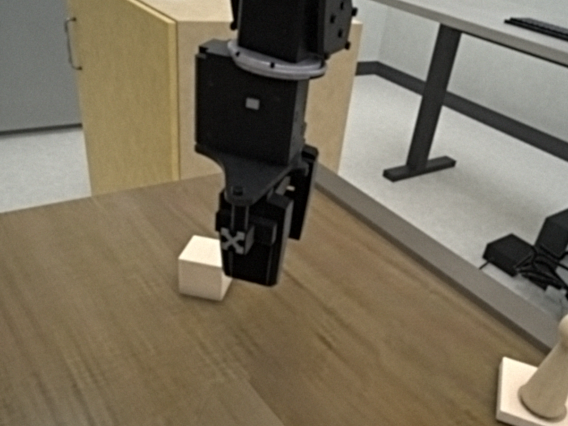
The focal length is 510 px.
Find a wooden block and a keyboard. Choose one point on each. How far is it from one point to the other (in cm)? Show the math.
Wooden block: at (203, 262), depth ≈ 31.4 cm
Keyboard: at (565, 36), depth ≈ 141.8 cm
Gap in the image plane ≈ 93.0 cm
Depth gap = 141.8 - 31.4 = 110.4 cm
Straight-line distance = √(gap in the image plane² + depth gap²) = √(93.0² + 110.4²) = 144.4 cm
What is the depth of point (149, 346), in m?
0.288
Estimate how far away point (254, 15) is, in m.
0.207
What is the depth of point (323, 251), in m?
0.396
